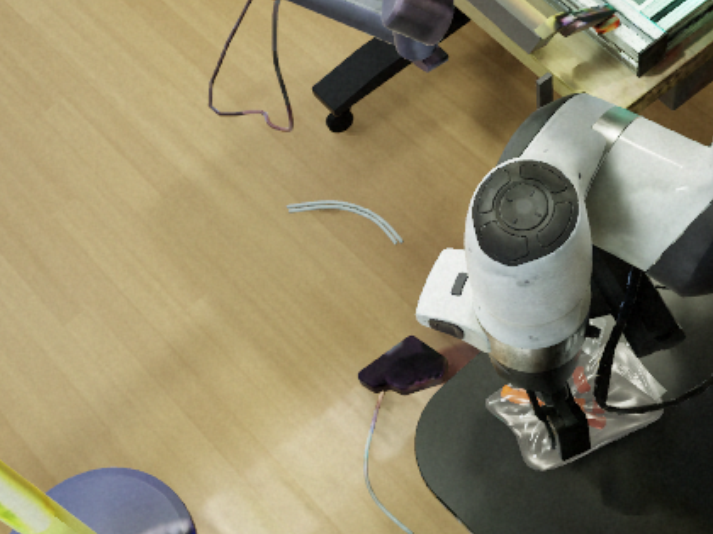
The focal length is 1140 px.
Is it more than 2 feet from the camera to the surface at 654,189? yes
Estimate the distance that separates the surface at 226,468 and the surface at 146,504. 0.4 feet
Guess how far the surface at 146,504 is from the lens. 5.9 feet
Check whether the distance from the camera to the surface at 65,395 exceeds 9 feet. no
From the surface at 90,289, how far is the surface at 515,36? 3.6 feet
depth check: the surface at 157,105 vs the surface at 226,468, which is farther the surface at 157,105
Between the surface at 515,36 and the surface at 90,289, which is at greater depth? the surface at 90,289
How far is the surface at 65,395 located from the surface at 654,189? 4.6 feet
